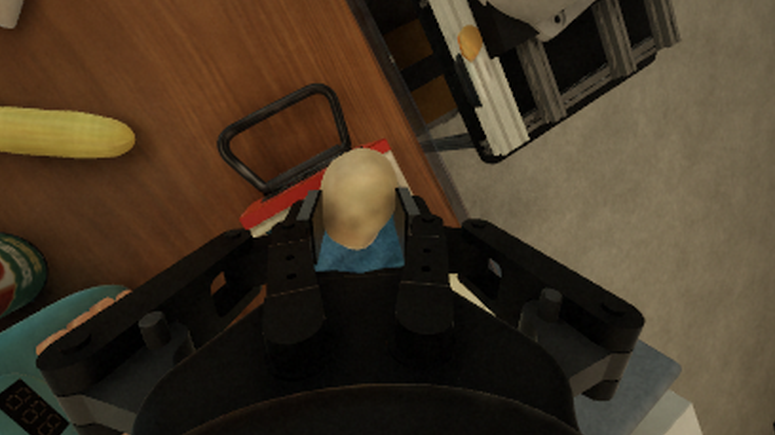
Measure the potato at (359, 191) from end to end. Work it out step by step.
Real size ~ 5.2 cm
Edge pixels: (359, 148), (359, 248)
Size in pixels = 248 - 148 = 100 px
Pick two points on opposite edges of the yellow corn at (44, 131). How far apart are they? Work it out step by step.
Real size ~ 3.0 cm
Edge pixels: (43, 155), (46, 110)
Size in pixels = sqrt((46 - 43)**2 + (155 - 110)**2) = 45 px
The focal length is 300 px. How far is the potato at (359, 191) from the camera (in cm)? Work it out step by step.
Depth = focal length * real size / size in pixels = 300 * 5.2 / 100 = 15.6 cm
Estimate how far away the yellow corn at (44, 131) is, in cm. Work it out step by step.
Depth = focal length * real size / size in pixels = 300 * 3.0 / 45 = 20.0 cm
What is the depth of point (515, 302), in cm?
9.3
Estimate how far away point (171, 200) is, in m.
0.248
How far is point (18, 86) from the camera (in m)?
0.213
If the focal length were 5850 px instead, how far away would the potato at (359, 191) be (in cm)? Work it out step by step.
Depth = focal length * real size / size in pixels = 5850 * 5.2 / 100 = 304.2 cm
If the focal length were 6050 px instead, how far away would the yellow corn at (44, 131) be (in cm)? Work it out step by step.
Depth = focal length * real size / size in pixels = 6050 * 3.0 / 45 = 403.3 cm
